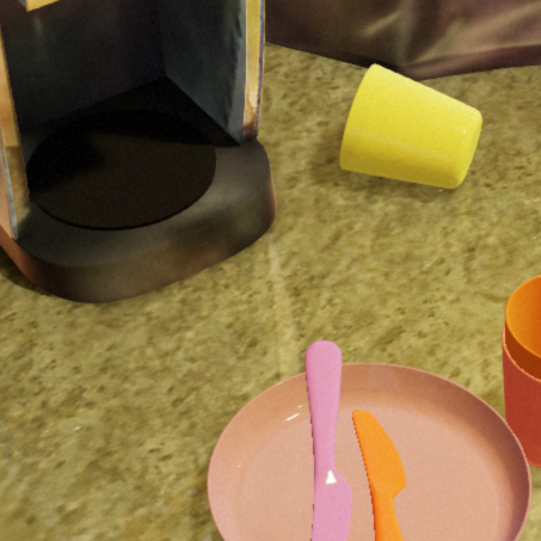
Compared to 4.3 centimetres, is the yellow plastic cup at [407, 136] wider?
yes
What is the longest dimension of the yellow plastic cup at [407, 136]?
roughly 9.2 centimetres
